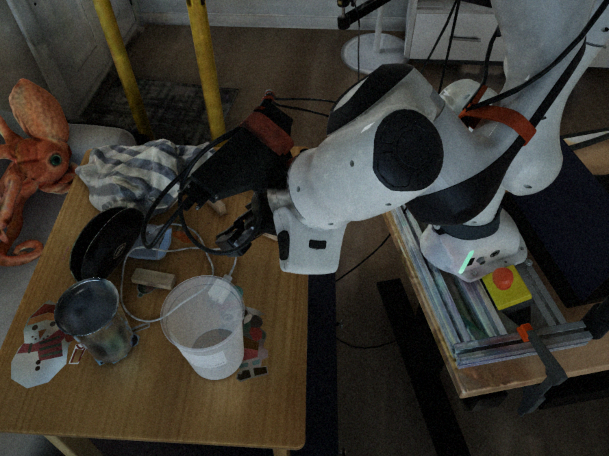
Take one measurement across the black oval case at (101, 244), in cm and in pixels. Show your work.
Physical span: about 16.0 cm
Edges: (75, 280), (130, 207)
Span in the image = sqrt((130 - 75)^2 + (280 - 207)^2) = 91 px
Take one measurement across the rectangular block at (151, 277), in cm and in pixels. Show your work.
Physical span: about 7.8 cm
Edges: (132, 274), (174, 282)
Span in the image = sqrt((174 - 132)^2 + (282 - 274)^2) = 43 px
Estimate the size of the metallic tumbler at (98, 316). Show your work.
Physical span: about 13.8 cm
Edges: (66, 290), (132, 344)
Span in the image = sqrt((132 - 66)^2 + (344 - 290)^2) = 85 px
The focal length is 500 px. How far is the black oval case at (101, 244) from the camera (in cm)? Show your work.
Distance = focal length * physical span / span in the image = 500 * 16.0 / 91 = 87.9 cm
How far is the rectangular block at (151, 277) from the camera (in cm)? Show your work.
Distance = focal length * physical span / span in the image = 500 * 7.8 / 43 = 90.7 cm
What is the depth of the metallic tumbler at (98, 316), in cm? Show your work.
Distance = focal length * physical span / span in the image = 500 * 13.8 / 85 = 81.2 cm
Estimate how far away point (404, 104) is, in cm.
43.4
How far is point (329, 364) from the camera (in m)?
1.311
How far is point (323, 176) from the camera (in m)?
0.447
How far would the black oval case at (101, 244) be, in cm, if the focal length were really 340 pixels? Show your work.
Distance = focal length * physical span / span in the image = 340 * 16.0 / 91 = 59.8 cm
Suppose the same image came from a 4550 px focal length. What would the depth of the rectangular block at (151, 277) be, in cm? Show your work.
Distance = focal length * physical span / span in the image = 4550 * 7.8 / 43 = 825.3 cm
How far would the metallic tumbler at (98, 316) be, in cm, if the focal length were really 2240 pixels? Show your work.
Distance = focal length * physical span / span in the image = 2240 * 13.8 / 85 = 363.7 cm
